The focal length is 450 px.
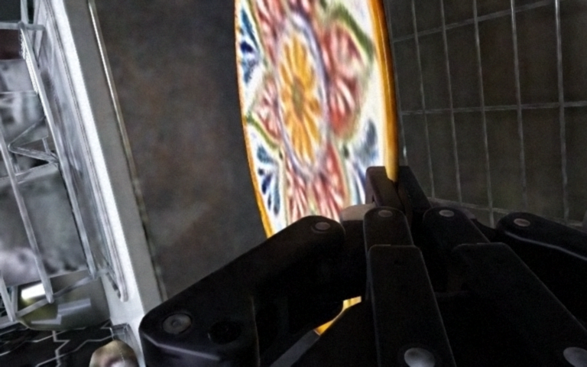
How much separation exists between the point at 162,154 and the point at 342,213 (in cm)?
34.0

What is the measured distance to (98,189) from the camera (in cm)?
48.9

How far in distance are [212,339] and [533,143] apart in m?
0.308

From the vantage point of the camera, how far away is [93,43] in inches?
15.91

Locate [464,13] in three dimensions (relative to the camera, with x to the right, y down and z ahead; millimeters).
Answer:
(127, -127, 336)

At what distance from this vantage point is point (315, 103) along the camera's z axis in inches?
10.10

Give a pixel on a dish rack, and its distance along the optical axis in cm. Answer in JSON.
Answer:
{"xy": [63, 169], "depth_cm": 55.4}

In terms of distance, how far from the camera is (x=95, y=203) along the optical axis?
55.9cm

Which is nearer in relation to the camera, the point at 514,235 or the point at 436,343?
the point at 436,343

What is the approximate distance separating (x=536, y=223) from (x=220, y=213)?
1.274 feet

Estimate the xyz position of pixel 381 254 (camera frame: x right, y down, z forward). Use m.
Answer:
(0.019, 0.016, 0.100)

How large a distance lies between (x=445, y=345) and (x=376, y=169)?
9.3 centimetres

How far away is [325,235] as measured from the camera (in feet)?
0.379

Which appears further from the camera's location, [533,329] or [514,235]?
[514,235]

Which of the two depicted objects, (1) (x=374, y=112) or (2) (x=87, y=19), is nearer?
(1) (x=374, y=112)

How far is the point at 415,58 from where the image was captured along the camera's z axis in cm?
38.8

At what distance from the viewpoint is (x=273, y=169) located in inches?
14.44

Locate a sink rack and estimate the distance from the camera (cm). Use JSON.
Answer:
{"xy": [559, 84], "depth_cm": 26.5}

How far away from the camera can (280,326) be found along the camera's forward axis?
11.0 cm
